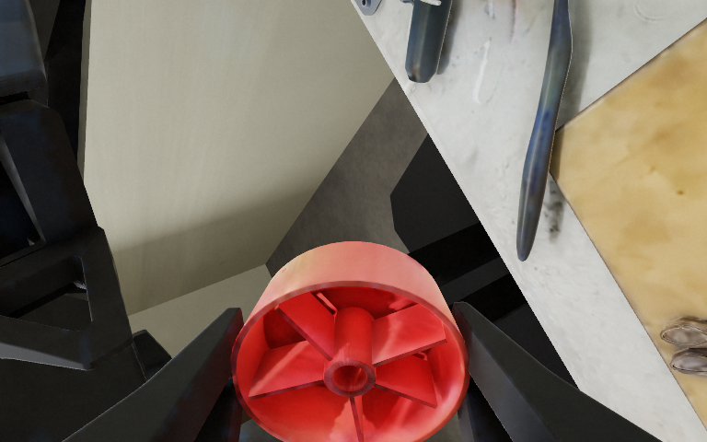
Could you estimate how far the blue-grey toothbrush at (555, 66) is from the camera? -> 8.7 inches
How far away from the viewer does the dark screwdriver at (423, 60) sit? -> 11.3 inches
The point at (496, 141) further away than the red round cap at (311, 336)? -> yes
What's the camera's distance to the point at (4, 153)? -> 6.9 inches
